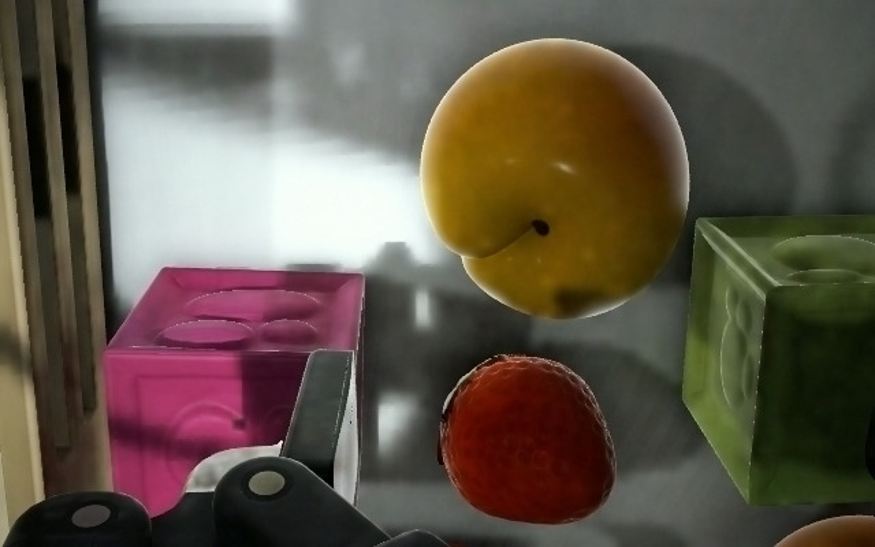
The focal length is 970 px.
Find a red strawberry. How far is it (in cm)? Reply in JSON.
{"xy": [529, 423], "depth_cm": 23.2}
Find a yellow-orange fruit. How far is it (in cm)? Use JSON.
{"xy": [588, 193], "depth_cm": 19.1}
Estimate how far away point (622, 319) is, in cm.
26.6
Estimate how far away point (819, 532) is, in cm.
26.1
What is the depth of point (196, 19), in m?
0.23
